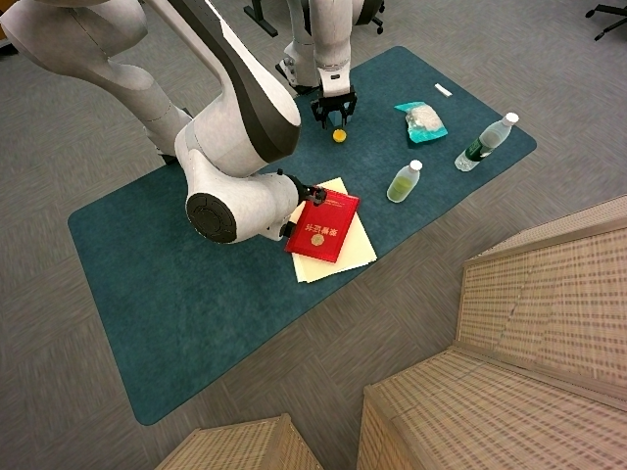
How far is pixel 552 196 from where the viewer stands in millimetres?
1466

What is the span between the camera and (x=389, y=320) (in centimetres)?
124.2

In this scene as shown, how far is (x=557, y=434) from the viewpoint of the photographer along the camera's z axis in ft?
1.636

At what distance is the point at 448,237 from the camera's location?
1395 millimetres

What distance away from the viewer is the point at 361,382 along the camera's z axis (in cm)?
114.6

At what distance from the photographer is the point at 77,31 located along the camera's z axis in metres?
0.415

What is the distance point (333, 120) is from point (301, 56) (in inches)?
10.19

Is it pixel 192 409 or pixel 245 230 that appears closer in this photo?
pixel 245 230

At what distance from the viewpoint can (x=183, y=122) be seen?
2.241 ft

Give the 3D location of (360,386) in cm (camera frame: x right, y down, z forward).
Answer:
(25.8, 84.1, 114.1)

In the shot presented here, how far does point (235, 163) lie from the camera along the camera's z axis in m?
0.262

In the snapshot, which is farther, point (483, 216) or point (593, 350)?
point (483, 216)

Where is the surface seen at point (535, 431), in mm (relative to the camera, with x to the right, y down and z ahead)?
(569, 504, 527)

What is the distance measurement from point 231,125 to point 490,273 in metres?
1.361

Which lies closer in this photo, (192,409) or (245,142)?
(245,142)

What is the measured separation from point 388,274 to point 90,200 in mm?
2281

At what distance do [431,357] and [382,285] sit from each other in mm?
454
